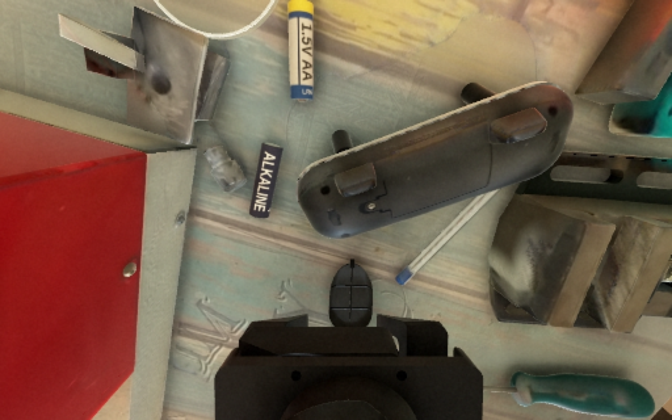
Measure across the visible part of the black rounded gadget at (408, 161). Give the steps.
Actual size ≈ 14.4 cm
Edges: (296, 199), (573, 106)
Size in the image = √((573 - 296)² + (199 - 106)²) = 292 px
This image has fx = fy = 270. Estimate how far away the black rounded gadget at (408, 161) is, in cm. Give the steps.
Distance from the camera = focal length · actual size / size in the image = 270 · 14.4 / 292 = 13.3 cm
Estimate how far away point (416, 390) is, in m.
0.10
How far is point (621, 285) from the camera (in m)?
0.15
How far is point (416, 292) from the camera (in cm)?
21.2
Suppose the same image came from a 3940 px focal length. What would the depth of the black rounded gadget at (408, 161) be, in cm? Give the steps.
Distance from the camera = focal length · actual size / size in the image = 3940 · 14.4 / 292 = 194.3 cm
